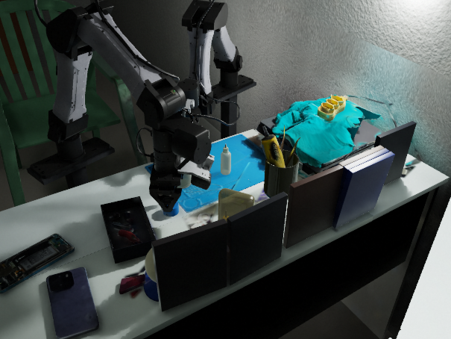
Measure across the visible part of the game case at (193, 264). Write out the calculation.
Physical span ~ 13.4 cm
Endpoints: (155, 277), (226, 254)
Span in the image = sqrt((226 - 155)**2 + (277 - 254)**2) = 75 px
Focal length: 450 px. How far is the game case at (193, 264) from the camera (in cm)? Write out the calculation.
Depth = focal length * physical span / span in the image = 450 * 13.4 / 75 = 80.4 cm
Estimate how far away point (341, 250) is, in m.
1.12
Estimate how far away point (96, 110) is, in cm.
213.2
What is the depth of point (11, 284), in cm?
85.5
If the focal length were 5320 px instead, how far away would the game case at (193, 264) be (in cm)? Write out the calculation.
Depth = focal length * physical span / span in the image = 5320 * 13.4 / 75 = 950.5 cm
